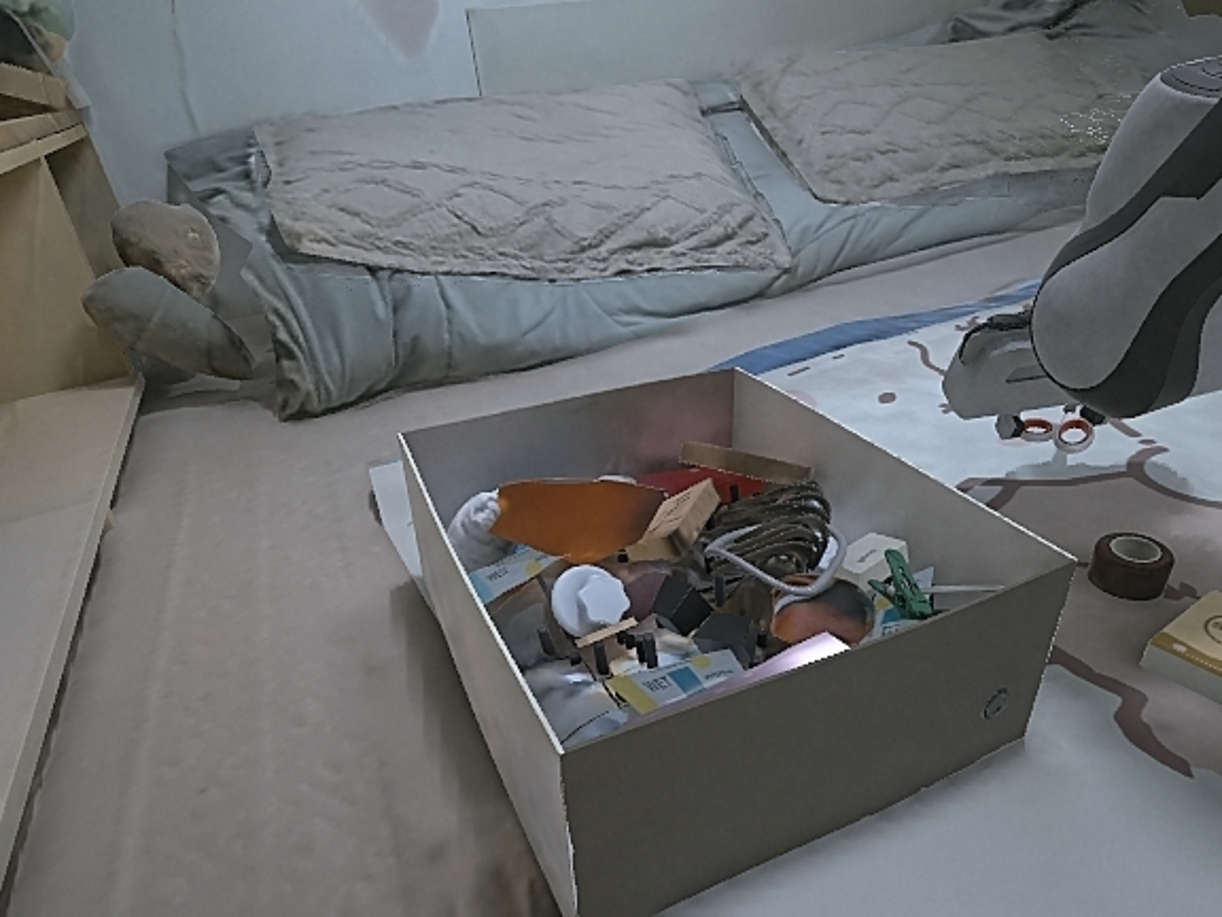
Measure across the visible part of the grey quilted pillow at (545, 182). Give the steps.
Actual span ~ 69.3 cm
Edges: (265, 198), (733, 172)
Apparent span = sqrt((733 - 265)**2 + (198 - 172)**2) = 469 px
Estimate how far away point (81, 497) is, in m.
0.686
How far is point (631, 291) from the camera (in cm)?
109.0
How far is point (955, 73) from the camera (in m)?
1.474
